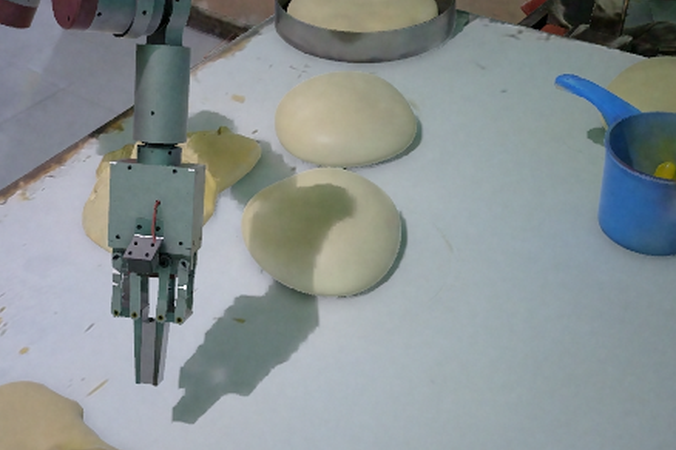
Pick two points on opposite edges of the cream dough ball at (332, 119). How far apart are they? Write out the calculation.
Physical size ≈ 19.9 cm
Endpoints: (275, 119), (414, 119)
Apparent size = 414 - 275 = 139 px
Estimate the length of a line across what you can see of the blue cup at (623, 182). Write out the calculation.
Physical size ≈ 15.9 cm
Endpoints: (605, 235), (648, 112)
Apparent size = sqrt((648 - 605)^2 + (235 - 112)^2) = 130 px
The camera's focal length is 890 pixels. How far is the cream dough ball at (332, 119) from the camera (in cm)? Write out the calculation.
Depth = focal length * physical size / apparent size = 890 * 19.9 / 139 = 127.4 cm
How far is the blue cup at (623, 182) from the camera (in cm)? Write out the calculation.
Depth = focal length * physical size / apparent size = 890 * 15.9 / 130 = 108.9 cm
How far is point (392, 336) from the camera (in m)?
0.991
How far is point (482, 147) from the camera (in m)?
1.267
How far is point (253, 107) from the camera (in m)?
1.383
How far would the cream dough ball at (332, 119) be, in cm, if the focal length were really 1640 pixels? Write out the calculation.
Depth = focal length * physical size / apparent size = 1640 * 19.9 / 139 = 234.8 cm
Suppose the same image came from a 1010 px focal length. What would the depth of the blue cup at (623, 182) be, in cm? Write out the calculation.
Depth = focal length * physical size / apparent size = 1010 * 15.9 / 130 = 123.5 cm
